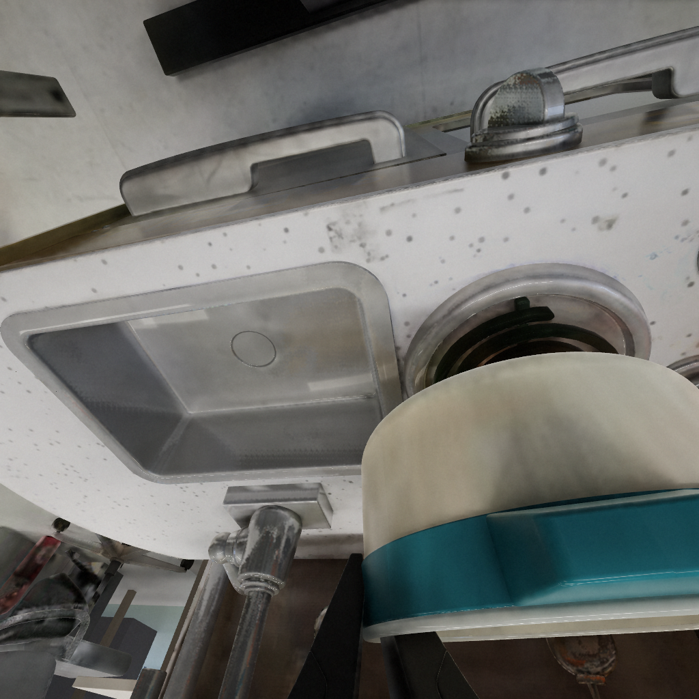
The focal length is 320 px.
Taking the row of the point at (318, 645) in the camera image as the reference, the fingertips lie above it.
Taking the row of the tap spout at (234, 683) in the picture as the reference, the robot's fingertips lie above it.
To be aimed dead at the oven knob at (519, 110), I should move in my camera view up.
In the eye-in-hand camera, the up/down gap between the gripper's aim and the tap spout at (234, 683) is 16.7 centimeters down.
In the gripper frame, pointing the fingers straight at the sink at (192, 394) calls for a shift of 16.7 centimeters to the left and 5.5 centimeters down.
